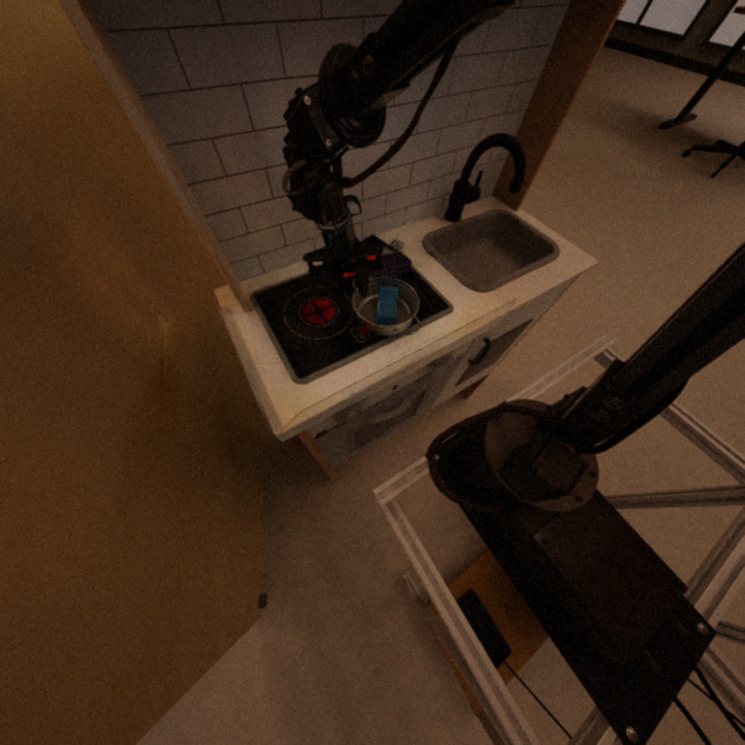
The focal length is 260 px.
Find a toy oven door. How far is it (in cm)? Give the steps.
Location: (388, 421)
Edges: (324, 453), (449, 380)
Size in pixels = sqrt((449 - 324)^2 + (453 - 380)^2) = 145 px
Actual size ≈ 32.9 cm
Depth = focal length * actual size / size in pixels = 260 * 32.9 / 145 = 59.0 cm
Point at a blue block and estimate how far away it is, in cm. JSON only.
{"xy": [391, 296], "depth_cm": 39.4}
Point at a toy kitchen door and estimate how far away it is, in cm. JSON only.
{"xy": [475, 363], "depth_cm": 56.3}
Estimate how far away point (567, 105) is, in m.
0.43
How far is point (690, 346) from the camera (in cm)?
11.6
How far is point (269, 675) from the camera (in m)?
0.68
